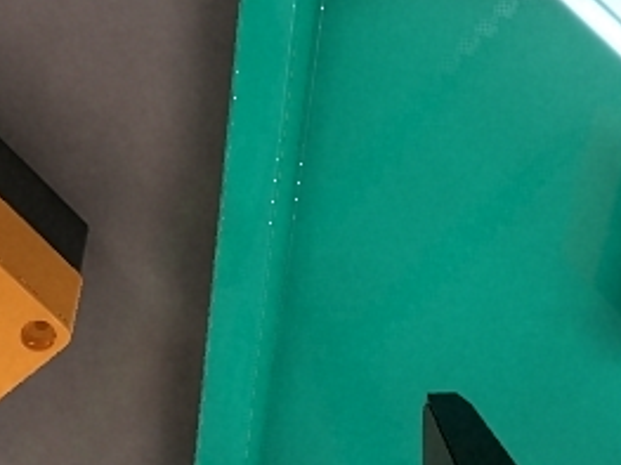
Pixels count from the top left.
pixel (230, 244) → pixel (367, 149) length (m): 0.057
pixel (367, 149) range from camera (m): 0.273
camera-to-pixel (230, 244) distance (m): 0.249
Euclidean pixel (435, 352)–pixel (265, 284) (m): 0.082
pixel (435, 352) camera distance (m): 0.310
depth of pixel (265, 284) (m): 0.258
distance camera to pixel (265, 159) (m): 0.239
